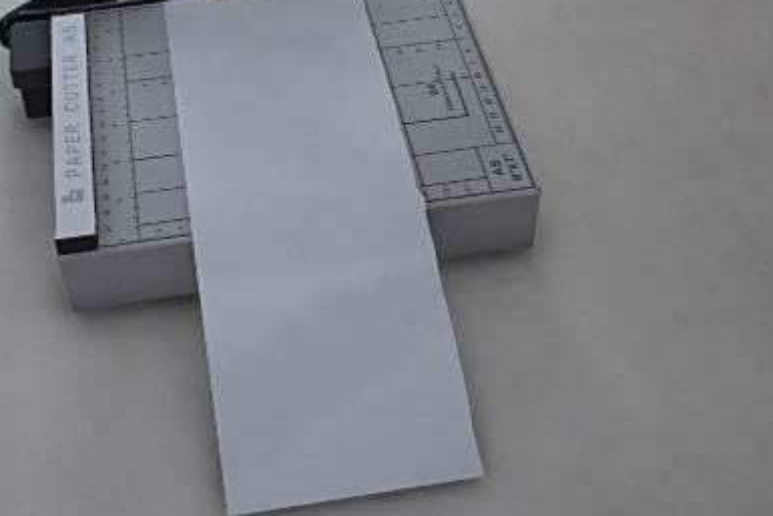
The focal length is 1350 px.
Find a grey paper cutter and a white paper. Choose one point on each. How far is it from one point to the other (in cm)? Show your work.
Grey paper cutter: pixel (83, 67), depth ≈ 68.5 cm
White paper: pixel (247, 69), depth ≈ 69.0 cm
Difference across the image ≈ 8.3 cm
Depth difference = 69.0 - 68.5 = 0.5 cm
Straight-line distance = √(difference across the image² + depth difference²) = √(8.3² + 0.5²) = 8.3 cm
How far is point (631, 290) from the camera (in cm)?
62.0
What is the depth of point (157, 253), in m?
0.607
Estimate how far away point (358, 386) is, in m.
0.563
